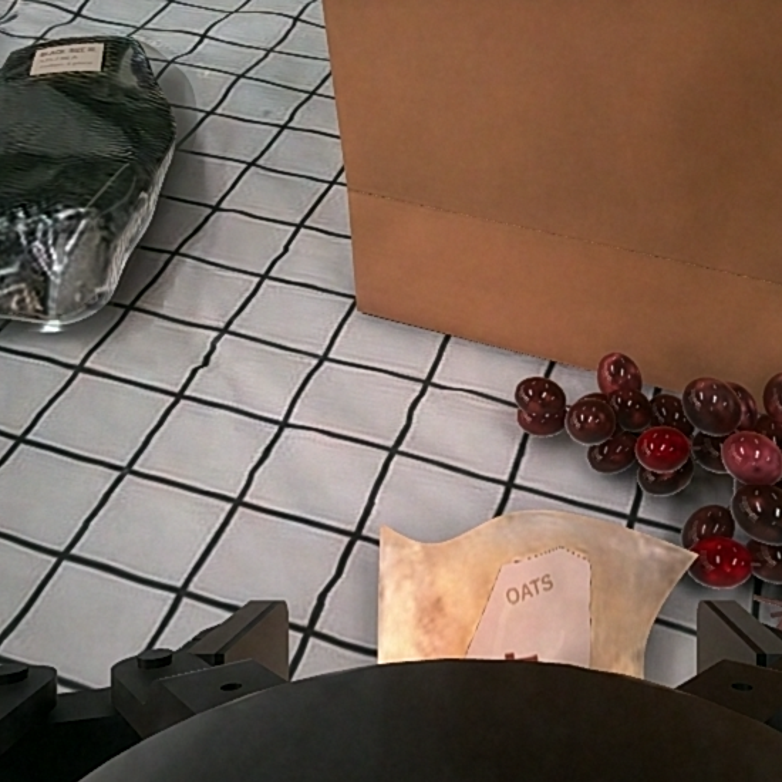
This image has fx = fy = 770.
**You're trying to reach the spot at <13, 620>. Move left or right?**
left

**Give the lateral move that would center the gripper on the spot at <314, 198>. Report lengths in cm.**
left 9.5

**What vertical correction in the tool frame aligns the tool tip with the spot at <314, 198> in cm?**
up 15.8

**How far forward, along the gripper's axis, is the spot at <314, 198> from the tips of the jaws in cm?**
23.5

**How far into the scene is the spot at <13, 620>, counting from the camera in cm?**
25.9

